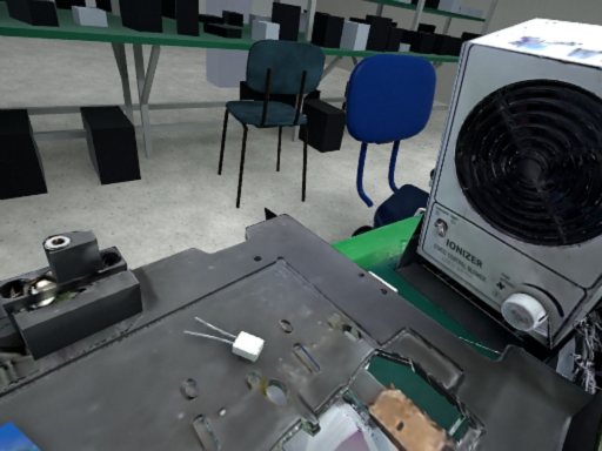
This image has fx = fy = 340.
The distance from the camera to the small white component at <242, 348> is 13.0 centimetres.
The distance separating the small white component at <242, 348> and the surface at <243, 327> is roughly 1.7 centimetres.
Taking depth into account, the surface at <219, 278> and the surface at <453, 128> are 21.2 centimetres apart.
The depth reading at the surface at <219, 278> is 16.4 centimetres.
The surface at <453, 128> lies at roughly 26.6 centimetres from the camera.
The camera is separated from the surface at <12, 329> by 12.7 centimetres.
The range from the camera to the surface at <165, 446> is 10.5 centimetres.
